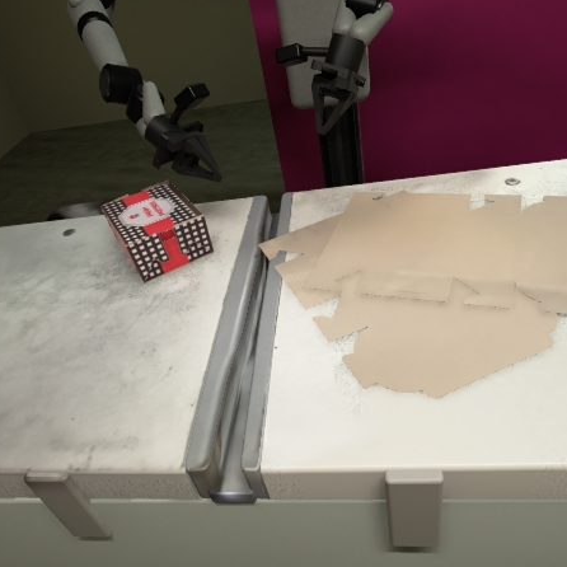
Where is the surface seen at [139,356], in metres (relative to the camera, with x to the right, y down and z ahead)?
(-0.210, 0.107, 0.745)

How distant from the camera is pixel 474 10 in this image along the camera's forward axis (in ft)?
5.121

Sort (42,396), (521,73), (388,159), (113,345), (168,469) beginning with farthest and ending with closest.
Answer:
(388,159)
(521,73)
(113,345)
(42,396)
(168,469)

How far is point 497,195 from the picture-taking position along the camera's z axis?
90.9 cm

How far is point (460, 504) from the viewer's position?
571mm

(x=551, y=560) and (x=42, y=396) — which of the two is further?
(x=42, y=396)

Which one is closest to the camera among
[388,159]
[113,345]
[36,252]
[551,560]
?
[551,560]

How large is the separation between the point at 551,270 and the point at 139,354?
0.595 metres

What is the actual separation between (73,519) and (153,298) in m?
0.350

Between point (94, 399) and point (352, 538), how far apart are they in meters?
0.384

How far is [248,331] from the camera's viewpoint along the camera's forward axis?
767 mm

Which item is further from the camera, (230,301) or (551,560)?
(230,301)

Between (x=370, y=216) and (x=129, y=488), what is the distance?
0.588m

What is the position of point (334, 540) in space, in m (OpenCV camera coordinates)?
(0.066, 0.331, 0.651)

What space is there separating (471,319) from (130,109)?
0.655 metres

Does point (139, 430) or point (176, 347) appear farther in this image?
point (176, 347)

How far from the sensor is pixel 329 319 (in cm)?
73.4

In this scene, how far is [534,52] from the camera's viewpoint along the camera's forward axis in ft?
5.303

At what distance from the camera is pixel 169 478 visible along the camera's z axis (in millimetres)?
590

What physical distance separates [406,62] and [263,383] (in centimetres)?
134.5

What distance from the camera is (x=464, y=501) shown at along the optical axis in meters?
0.568

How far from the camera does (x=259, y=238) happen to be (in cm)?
94.1

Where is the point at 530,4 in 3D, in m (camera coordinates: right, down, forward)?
(0.699, -0.787, 1.541)
